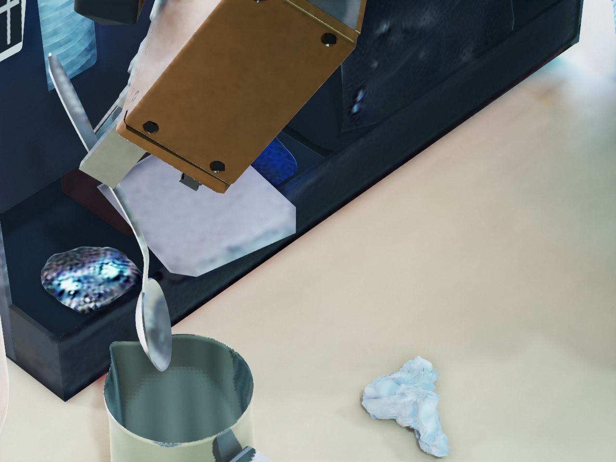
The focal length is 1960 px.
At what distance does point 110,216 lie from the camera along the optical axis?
1031 millimetres

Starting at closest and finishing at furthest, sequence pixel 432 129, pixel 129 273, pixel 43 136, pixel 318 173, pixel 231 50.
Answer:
1. pixel 231 50
2. pixel 43 136
3. pixel 129 273
4. pixel 318 173
5. pixel 432 129

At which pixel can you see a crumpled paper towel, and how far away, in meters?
(396,402), 0.959 meters

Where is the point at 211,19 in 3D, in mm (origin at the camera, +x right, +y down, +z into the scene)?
(-31, -67, 623)

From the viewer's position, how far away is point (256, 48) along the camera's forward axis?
62.9 centimetres

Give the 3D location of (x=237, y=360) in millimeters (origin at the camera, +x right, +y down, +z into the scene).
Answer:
(-31, 58, 872)

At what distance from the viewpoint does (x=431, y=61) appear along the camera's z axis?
1.119 metres

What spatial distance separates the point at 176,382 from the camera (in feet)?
2.946

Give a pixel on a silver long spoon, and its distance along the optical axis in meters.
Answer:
(152,341), 0.839 meters

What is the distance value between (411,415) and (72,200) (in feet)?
0.748

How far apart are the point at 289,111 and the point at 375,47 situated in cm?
42.7

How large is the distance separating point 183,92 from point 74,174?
1.315 feet

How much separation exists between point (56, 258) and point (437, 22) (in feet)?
0.860

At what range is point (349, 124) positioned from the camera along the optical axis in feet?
3.575

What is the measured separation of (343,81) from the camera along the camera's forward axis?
1.058m

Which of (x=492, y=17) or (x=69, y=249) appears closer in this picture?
(x=69, y=249)

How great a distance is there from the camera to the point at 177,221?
1.004m

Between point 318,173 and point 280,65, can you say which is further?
point 318,173

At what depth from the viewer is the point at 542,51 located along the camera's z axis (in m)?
1.176
